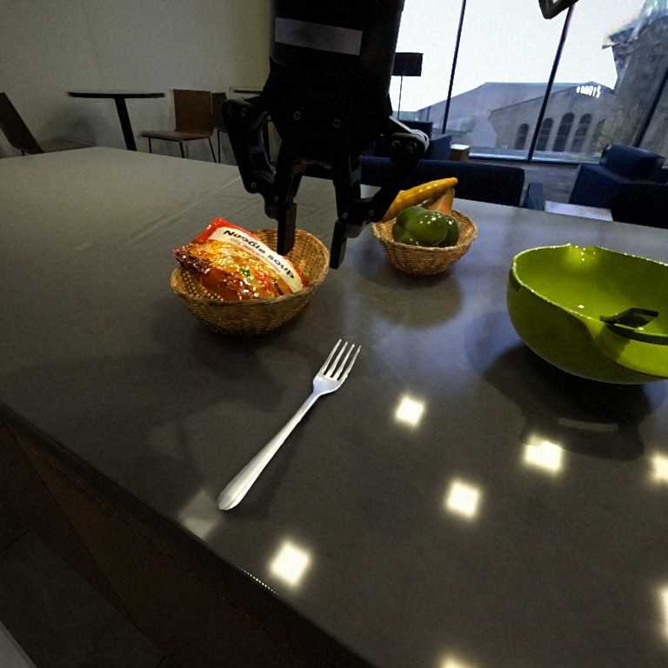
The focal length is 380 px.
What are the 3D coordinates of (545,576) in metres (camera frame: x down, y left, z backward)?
(0.147, -0.129, -0.233)

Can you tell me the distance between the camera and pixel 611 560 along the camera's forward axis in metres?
0.241

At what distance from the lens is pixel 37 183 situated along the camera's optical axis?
1.037 metres

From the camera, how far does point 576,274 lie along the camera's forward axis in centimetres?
45.7

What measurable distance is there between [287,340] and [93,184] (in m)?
0.944

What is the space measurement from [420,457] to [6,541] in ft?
4.710

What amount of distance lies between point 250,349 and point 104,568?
1.871 ft

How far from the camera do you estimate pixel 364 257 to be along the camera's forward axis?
64.4 cm

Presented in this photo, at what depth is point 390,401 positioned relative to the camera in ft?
1.172

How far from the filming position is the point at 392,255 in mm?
553

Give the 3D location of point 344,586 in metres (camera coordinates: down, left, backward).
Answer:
(0.149, -0.006, -0.226)

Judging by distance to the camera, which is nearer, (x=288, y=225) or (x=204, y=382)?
(x=288, y=225)

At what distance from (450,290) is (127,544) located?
53.1cm

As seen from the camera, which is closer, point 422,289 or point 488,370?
point 488,370

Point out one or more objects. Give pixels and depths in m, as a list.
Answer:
- silver utensil (253, 467): 0.290 m

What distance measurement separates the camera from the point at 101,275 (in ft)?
1.875

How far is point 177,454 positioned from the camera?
0.303 m

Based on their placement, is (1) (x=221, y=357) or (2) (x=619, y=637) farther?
(1) (x=221, y=357)
